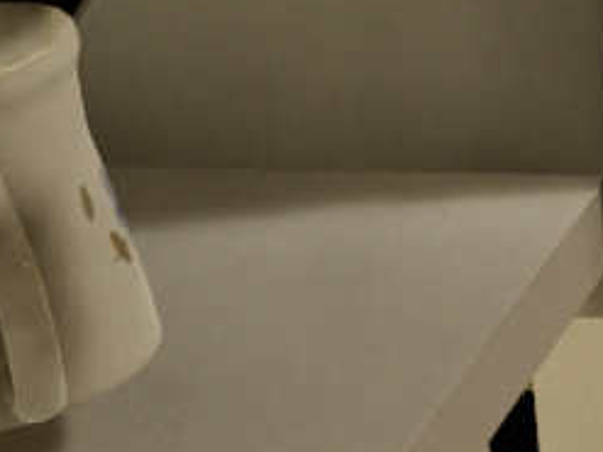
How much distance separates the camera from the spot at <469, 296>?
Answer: Roughly 0.613 m
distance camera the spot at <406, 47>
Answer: Roughly 0.678 m
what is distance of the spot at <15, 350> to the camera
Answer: Roughly 0.510 m
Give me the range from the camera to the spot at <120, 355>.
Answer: Roughly 0.544 m
